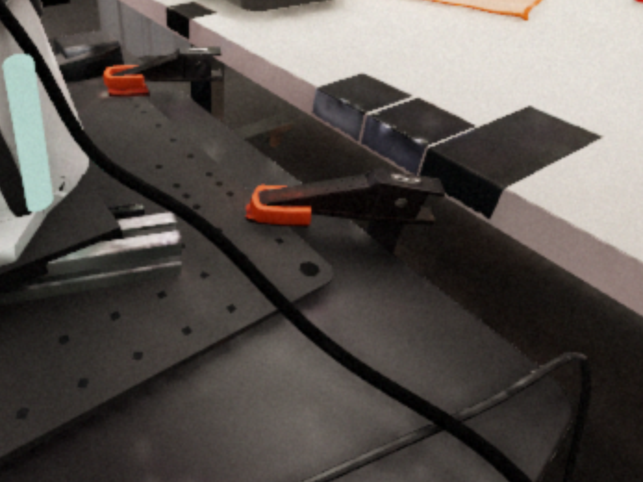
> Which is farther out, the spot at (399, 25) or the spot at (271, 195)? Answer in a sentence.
Between the spot at (399, 25) and the spot at (271, 195), the one lying at greater depth is the spot at (399, 25).
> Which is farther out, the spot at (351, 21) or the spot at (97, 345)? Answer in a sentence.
Between the spot at (351, 21) and the spot at (97, 345), the one lying at greater depth is the spot at (351, 21).
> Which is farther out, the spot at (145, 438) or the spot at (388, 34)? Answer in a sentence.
Between the spot at (145, 438) and the spot at (388, 34), the one lying at greater depth is the spot at (388, 34).
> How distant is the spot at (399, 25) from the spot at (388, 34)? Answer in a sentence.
A straight line from the spot at (388, 34) to the spot at (399, 25) would be 3.3 cm long.
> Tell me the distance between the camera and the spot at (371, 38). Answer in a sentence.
The spot at (371, 38) lies at roughly 45.2 cm from the camera.
